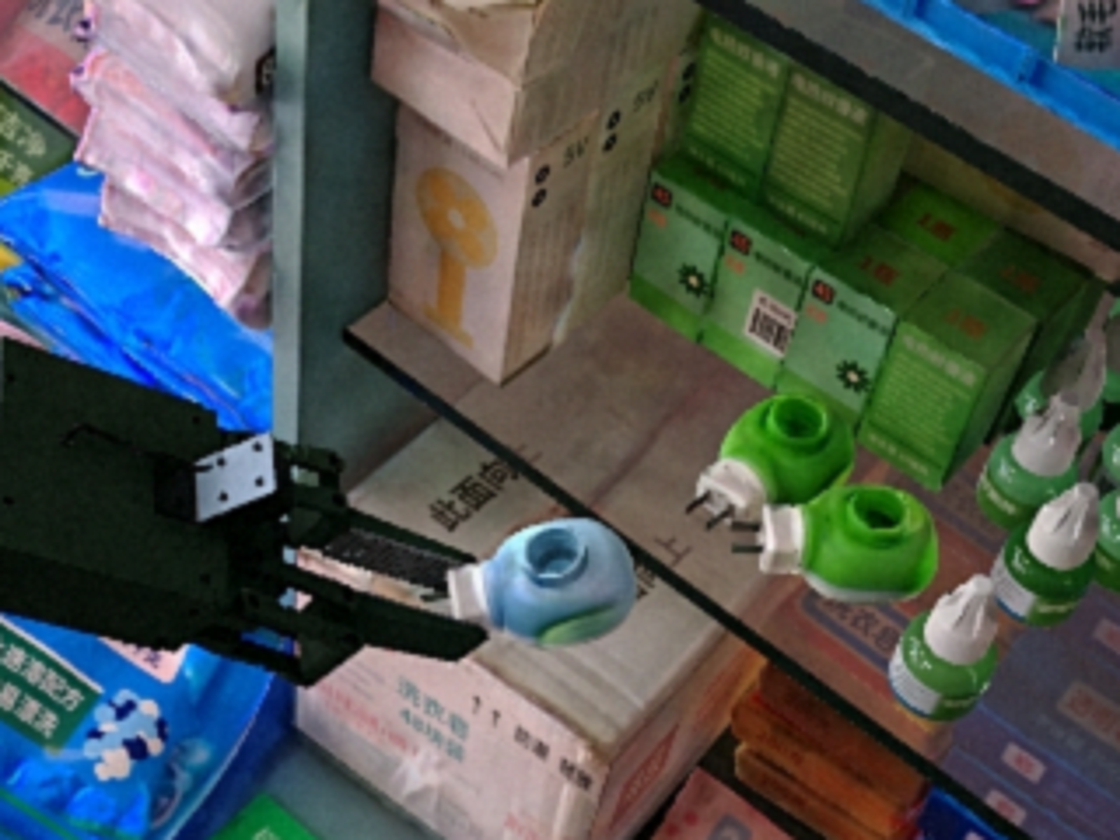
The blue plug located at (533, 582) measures 5.1 centimeters across.
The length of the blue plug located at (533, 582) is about 7.8 centimeters.
